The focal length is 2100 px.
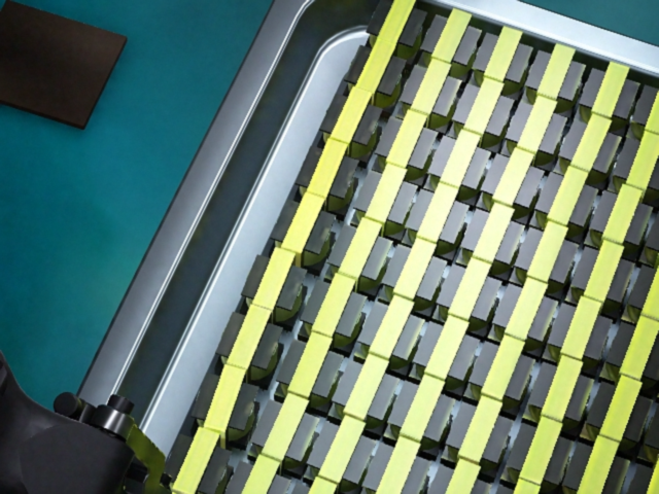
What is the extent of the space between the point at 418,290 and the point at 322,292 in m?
0.033

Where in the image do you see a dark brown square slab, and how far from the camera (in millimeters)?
(37, 58), 797 millimeters

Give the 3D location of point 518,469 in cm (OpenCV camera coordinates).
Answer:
(6.3, 7.4, 70.0)

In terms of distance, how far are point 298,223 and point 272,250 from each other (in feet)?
0.057

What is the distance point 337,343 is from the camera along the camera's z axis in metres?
0.730

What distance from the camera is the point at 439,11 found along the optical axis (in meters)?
0.800

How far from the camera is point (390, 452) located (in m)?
0.701

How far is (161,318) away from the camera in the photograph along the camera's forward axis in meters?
0.731

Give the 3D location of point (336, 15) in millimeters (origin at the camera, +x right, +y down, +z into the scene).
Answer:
(3, -89, 807)

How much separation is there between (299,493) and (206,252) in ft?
0.344

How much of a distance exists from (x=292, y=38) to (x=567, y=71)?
0.104 metres

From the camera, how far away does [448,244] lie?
748mm

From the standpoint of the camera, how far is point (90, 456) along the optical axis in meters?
0.506

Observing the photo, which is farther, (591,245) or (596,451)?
(591,245)

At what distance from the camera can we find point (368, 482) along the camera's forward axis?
27.39 inches

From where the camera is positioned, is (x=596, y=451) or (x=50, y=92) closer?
(x=596, y=451)

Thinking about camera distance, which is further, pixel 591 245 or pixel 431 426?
pixel 591 245

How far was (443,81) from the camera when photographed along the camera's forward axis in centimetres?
77.2
